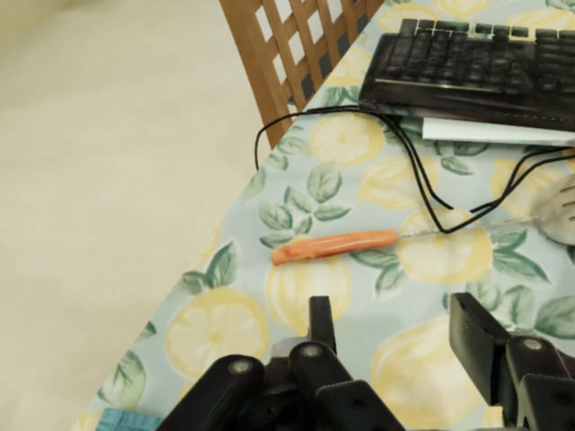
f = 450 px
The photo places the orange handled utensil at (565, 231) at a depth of 0.35 meters.
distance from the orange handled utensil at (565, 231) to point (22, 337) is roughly 1.31 meters
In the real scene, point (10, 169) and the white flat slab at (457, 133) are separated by 1.67 meters, point to point.
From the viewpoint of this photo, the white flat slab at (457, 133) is 0.42 meters away.
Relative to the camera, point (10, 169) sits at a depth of 1.63 meters.
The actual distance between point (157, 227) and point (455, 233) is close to 1.15 meters.
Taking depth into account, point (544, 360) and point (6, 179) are 1.82 meters apart.
